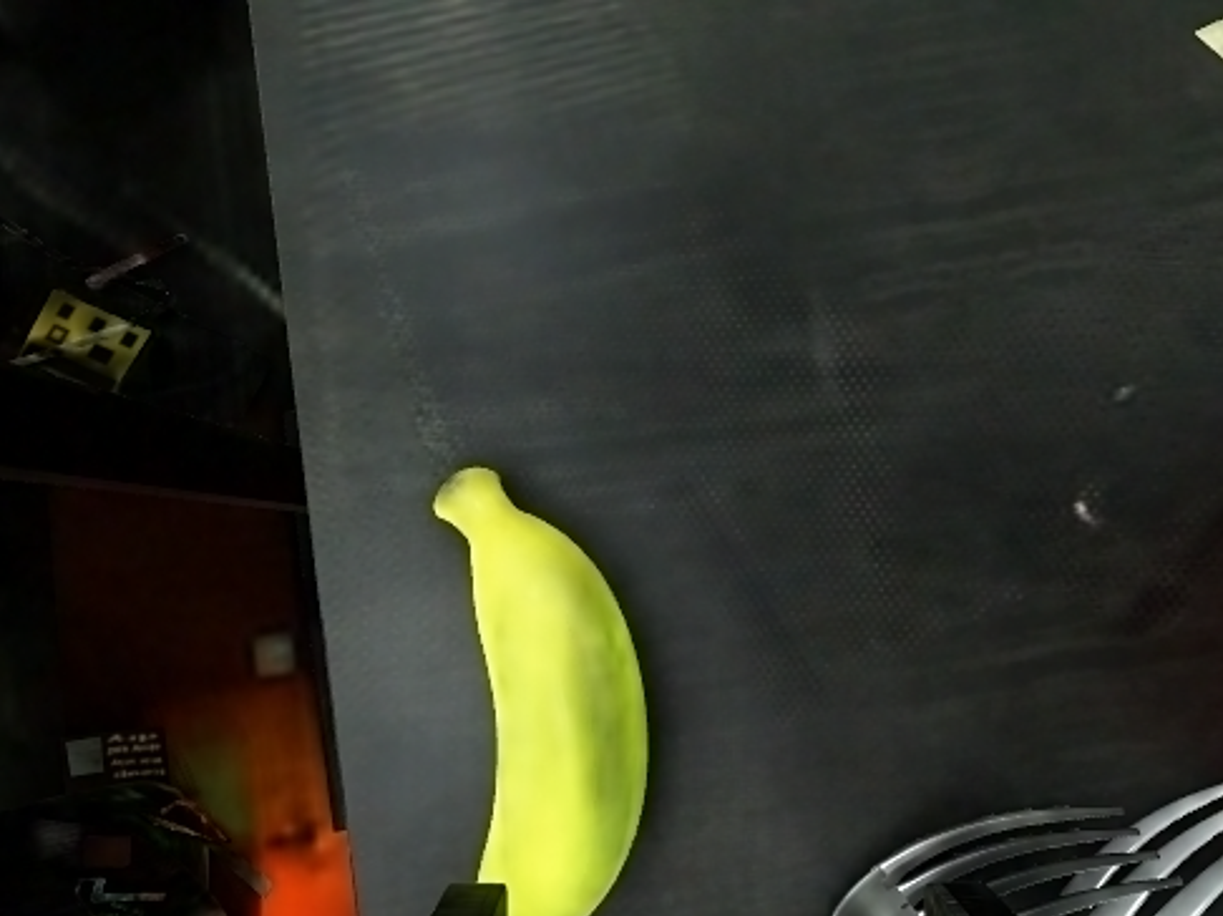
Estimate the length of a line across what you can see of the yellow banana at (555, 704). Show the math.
Real span ≈ 2.8 cm
Endpoints: (495, 711), (643, 694)
Span in the image = √((643 − 495)² + (711 − 694)²) = 149 px
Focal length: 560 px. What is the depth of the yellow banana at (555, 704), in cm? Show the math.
Depth = focal length × real span ÷ span in the image = 560 × 2.8 ÷ 149 = 10.5 cm
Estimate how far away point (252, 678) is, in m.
0.859
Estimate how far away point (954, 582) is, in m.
0.130
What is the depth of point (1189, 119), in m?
0.139
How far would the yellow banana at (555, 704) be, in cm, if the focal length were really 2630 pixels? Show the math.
Depth = focal length × real span ÷ span in the image = 2630 × 2.8 ÷ 149 = 49.4 cm
